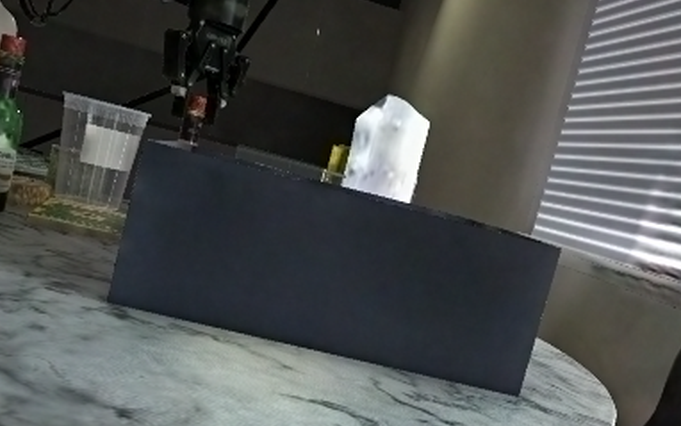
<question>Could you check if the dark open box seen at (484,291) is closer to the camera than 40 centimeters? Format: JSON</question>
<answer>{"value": false}</answer>
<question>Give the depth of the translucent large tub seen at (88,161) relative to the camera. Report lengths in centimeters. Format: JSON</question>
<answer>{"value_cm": 104.8}</answer>
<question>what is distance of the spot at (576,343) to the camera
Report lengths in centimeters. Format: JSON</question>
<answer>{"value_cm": 252.7}</answer>
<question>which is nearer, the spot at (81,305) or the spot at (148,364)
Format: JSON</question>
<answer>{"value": "spot at (148,364)"}</answer>
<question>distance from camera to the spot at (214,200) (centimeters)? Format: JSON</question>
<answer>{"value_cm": 54.8}</answer>
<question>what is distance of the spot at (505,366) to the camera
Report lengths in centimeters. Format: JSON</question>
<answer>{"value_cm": 57.6}</answer>
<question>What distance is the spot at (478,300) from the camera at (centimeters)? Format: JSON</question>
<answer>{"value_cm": 56.9}</answer>
